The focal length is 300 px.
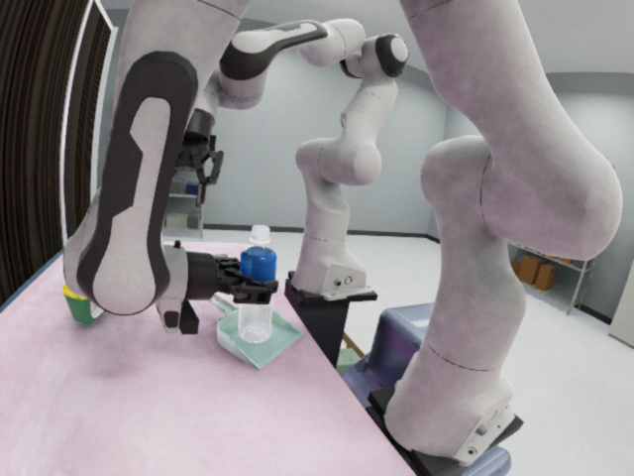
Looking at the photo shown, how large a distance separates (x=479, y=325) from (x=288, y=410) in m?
0.28

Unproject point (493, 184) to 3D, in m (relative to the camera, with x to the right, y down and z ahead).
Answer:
(0.163, -0.049, 0.240)

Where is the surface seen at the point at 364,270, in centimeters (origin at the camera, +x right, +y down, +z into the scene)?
(12.5, 8.6, 78.9)

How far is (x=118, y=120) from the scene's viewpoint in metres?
0.18

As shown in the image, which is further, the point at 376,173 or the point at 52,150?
the point at 52,150

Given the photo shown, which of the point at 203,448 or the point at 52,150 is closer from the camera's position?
the point at 203,448

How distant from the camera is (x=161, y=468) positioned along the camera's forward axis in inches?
9.25

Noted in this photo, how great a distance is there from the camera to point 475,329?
0.27 m

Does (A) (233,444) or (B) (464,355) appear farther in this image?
(A) (233,444)

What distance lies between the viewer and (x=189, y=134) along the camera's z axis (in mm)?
472

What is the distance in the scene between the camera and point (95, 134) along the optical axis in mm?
1232

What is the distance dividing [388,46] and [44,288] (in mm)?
1022

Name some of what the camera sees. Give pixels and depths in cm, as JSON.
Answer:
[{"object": "green dustpan", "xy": [280, 339], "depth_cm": 54.5}, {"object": "yellow lidded box", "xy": [87, 315], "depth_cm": 43.3}]

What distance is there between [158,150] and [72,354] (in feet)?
1.37

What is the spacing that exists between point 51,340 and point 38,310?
0.12 m

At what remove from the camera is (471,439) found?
0.30 m

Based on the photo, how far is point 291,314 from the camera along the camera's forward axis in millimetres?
649

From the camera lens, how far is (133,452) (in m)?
0.24
